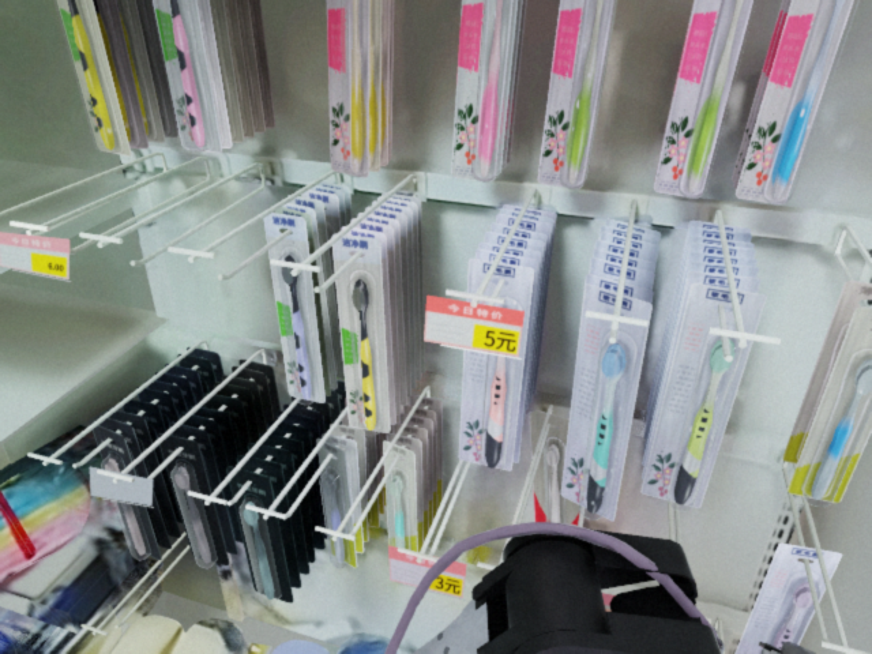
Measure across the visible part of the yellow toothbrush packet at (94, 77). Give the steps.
True size: about 3.1 cm
Edges: (76, 82), (111, 73)
Size in pixels = sqrt((111 - 76)^2 + (82 - 73)^2) = 36 px
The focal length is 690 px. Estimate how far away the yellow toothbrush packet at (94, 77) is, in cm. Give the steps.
Depth = focal length * true size / size in pixels = 690 * 3.1 / 36 = 59.4 cm
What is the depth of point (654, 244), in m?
0.618
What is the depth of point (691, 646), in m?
0.400
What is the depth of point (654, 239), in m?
0.637
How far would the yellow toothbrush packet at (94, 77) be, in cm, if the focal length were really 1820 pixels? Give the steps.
Depth = focal length * true size / size in pixels = 1820 * 3.1 / 36 = 156.7 cm
